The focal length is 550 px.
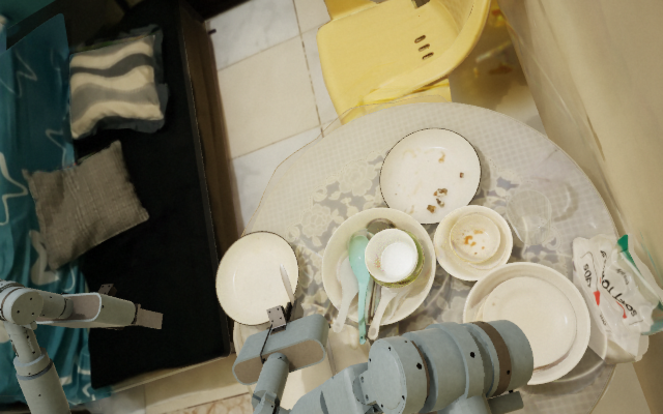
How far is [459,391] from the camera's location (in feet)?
1.513

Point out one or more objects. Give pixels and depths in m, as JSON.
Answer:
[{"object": "teal plastic ladle", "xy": [359, 248], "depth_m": 1.112}, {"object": "cream plate", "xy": [420, 165], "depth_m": 1.128}, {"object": "small cream bowl", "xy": [481, 236], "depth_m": 1.035}]

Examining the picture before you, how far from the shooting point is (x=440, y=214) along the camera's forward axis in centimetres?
107.5

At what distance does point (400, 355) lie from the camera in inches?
17.71

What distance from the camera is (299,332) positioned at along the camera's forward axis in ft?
2.910

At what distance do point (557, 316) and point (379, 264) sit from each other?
328 mm

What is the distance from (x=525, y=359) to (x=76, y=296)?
75.4cm

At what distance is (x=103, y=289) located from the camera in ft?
3.342

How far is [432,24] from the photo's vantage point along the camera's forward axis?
160.4 centimetres

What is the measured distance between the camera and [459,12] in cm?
152.4

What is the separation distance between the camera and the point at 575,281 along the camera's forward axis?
0.955m

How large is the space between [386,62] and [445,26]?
19.7 centimetres

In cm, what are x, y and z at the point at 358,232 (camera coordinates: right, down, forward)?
(5.6, 5.2, 111.9)

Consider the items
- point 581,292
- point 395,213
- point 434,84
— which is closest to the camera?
point 581,292

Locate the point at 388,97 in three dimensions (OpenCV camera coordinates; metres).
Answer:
(0.142, -0.269, 1.343)

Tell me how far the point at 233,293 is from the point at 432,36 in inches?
37.00

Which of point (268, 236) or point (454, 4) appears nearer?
point (268, 236)

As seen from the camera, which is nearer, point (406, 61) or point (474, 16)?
point (474, 16)
